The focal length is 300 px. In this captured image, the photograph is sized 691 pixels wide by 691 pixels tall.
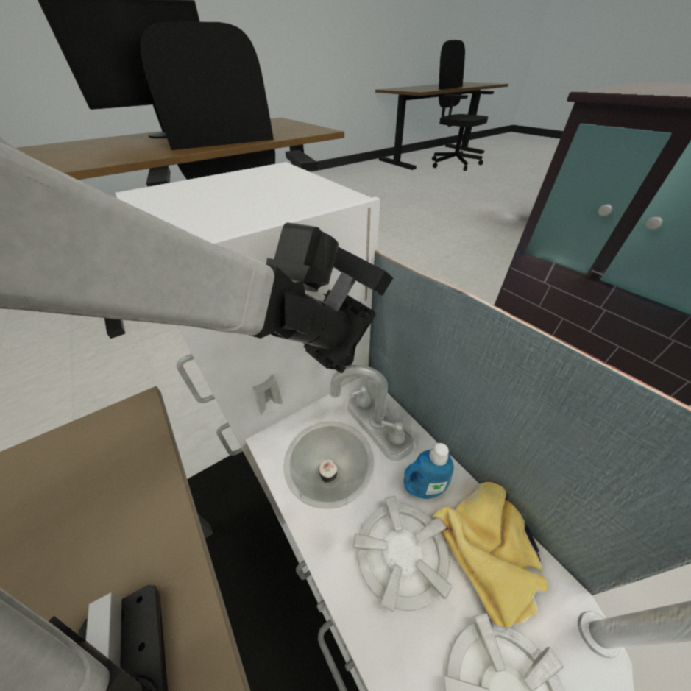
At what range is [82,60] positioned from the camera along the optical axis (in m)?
1.320

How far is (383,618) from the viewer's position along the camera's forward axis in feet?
1.243

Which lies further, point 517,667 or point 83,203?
point 517,667

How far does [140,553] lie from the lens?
13.79 inches

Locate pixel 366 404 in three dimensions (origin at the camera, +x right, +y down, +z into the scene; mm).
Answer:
(39, 117, 588)

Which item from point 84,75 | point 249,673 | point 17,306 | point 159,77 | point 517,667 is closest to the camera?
point 17,306

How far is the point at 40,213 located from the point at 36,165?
0.049ft

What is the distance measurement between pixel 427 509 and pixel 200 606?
32.6 centimetres

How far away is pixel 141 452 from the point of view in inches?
17.53

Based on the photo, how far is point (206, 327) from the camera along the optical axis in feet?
0.664

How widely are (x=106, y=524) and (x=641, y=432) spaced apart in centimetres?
59.8

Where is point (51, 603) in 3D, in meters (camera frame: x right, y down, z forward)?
(-0.321, 0.282, 0.317)

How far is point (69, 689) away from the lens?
0.154 m

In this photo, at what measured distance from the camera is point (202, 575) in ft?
1.096

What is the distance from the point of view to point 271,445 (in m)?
0.557
